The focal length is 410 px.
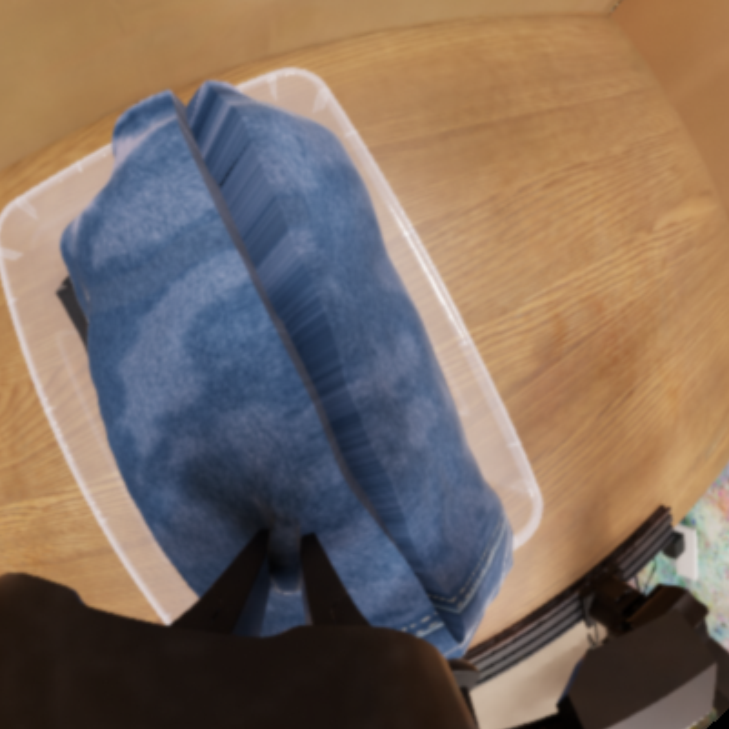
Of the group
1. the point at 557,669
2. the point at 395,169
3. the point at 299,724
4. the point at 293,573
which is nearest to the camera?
the point at 299,724

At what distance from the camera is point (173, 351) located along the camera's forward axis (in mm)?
140

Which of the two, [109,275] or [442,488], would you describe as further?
[442,488]

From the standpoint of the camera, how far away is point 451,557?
0.165 meters

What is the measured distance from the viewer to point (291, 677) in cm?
2.3

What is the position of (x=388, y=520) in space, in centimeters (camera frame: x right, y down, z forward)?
(1.0, 6.2, 15.5)

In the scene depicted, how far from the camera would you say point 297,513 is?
124 mm

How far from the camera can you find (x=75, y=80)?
250 millimetres

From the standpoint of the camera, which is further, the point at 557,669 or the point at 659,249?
the point at 557,669

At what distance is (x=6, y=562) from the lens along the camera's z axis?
1.017 feet

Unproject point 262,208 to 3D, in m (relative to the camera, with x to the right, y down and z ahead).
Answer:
(-0.041, -0.063, 0.154)

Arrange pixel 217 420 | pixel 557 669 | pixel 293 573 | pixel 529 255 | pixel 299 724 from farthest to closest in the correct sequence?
pixel 557 669
pixel 529 255
pixel 217 420
pixel 293 573
pixel 299 724

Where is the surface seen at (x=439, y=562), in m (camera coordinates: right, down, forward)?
(0.032, 0.084, 0.159)

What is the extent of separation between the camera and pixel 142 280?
141 mm

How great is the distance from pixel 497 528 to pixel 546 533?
287mm

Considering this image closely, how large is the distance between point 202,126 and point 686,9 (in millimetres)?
787

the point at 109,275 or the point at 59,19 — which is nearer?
the point at 109,275

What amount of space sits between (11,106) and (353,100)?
0.372m

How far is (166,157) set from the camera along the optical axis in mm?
134

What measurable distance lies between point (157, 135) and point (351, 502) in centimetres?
16.2

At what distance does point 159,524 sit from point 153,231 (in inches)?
4.84

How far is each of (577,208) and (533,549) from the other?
1.332 feet

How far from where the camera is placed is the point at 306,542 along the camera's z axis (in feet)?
0.402
